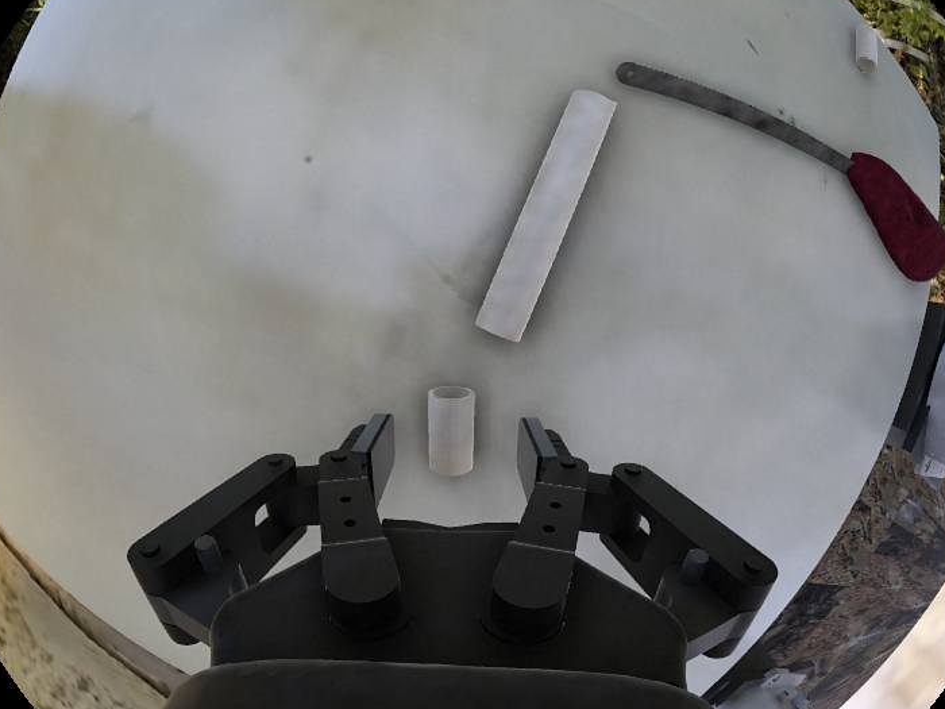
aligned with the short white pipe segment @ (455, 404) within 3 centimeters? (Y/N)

Y

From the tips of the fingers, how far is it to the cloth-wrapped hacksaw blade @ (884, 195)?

around 31.1 centimeters

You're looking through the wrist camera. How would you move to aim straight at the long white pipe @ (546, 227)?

right: 3.4 centimeters; up: 8.2 centimeters

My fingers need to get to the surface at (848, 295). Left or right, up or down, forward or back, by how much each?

right: 25.3 centimeters; up: 6.6 centimeters; forward: 3.2 centimeters

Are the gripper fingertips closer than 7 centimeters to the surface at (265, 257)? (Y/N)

N

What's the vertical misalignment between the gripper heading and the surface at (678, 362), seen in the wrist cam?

up: 2.4 centimeters

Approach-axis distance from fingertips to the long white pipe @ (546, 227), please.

around 0.7 centimeters

